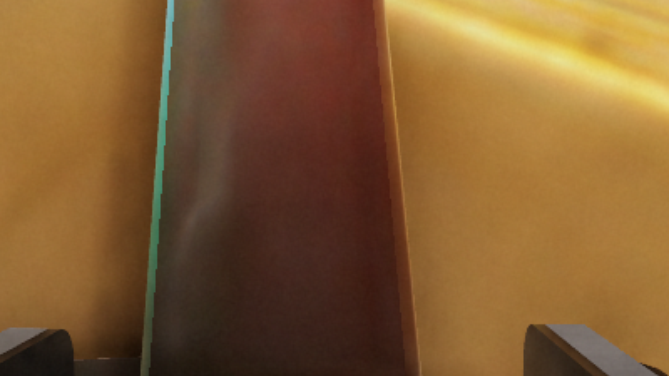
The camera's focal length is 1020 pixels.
Q1. How far is the spot at pixel (174, 291) from me, looking through this camera in centimetres? Roughly is fine.
A1. 13 centimetres.

Q2. What is the direct line distance between the spot at pixel (154, 102) and the spot at pixel (271, 276) in centimetres? Roughly is fine.
A2. 6 centimetres.

Q3. Distance of the spot at pixel (29, 288) from the lens in centimetres? Roughly is fine.
A3. 16 centimetres.

Q4. How much distance separates the camera from the spot at pixel (134, 315) in centimetres? Roughly is fine.
A4. 16 centimetres.

Q5. Need depth of the spot at pixel (631, 79) from the camera. Report lengths in centimetres. Roughly is fine.
A5. 18 centimetres.

Q6. What's farther from the viewpoint: the spot at pixel (271, 276) or the spot at pixel (283, 5)?
A6. The spot at pixel (283, 5).

Q7. I need the actual distance from the spot at pixel (631, 79) to the spot at pixel (29, 288), not the on-screen one. Report lengths in centimetres. Roughly is fine.
A7. 11 centimetres.

